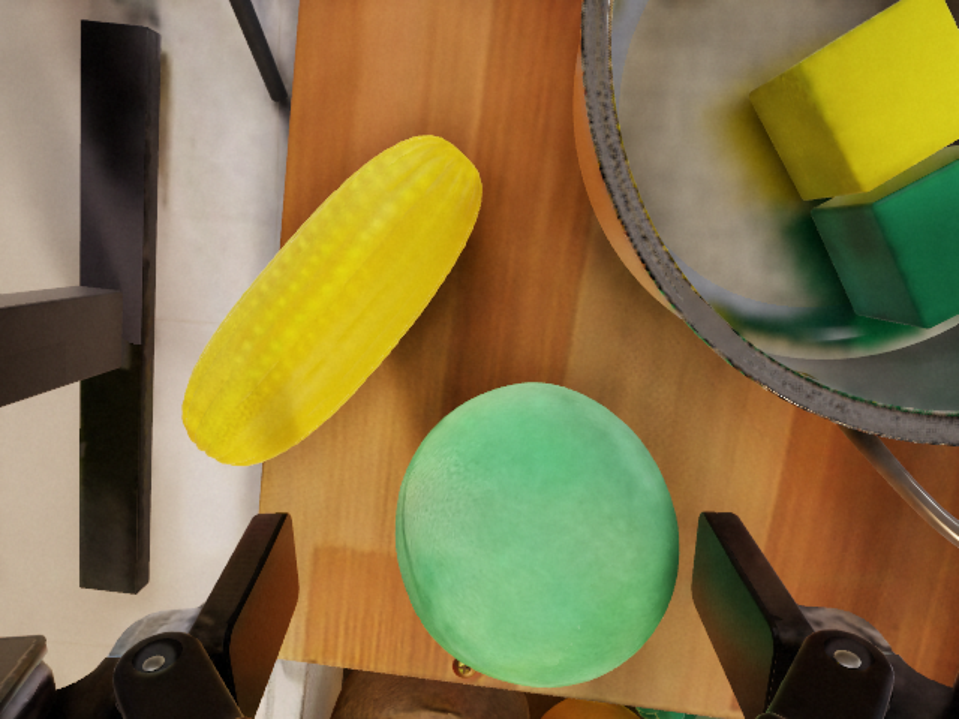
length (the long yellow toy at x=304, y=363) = 0.087 meters
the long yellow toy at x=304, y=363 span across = 0.033 meters
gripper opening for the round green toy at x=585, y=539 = 0.056 meters
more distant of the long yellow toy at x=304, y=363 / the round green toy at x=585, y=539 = The long yellow toy
